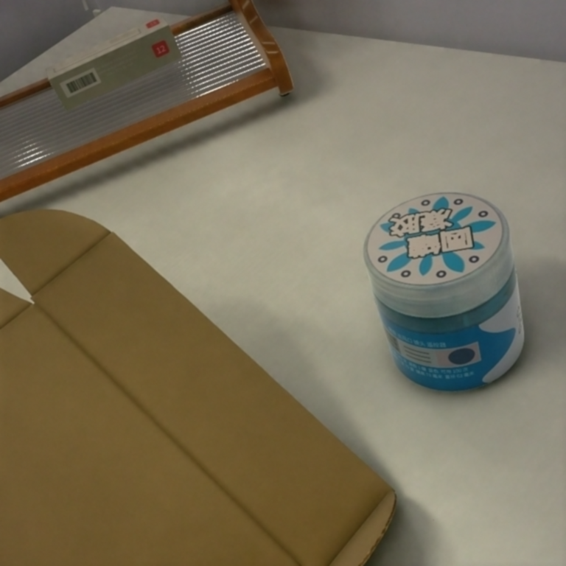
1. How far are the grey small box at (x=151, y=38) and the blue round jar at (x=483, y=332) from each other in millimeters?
The straight-line distance between the grey small box at (x=151, y=38) and the blue round jar at (x=483, y=332) is 432 mm.
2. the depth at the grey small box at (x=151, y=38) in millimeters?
The depth at the grey small box at (x=151, y=38) is 638 mm.
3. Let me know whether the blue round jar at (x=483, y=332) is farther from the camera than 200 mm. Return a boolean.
true
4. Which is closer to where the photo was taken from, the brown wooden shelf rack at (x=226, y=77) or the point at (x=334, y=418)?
Measured from the camera, the closer of the brown wooden shelf rack at (x=226, y=77) and the point at (x=334, y=418) is the point at (x=334, y=418).
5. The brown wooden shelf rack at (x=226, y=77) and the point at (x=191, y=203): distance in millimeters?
Taking depth into account, the brown wooden shelf rack at (x=226, y=77) and the point at (x=191, y=203) are 127 mm apart.
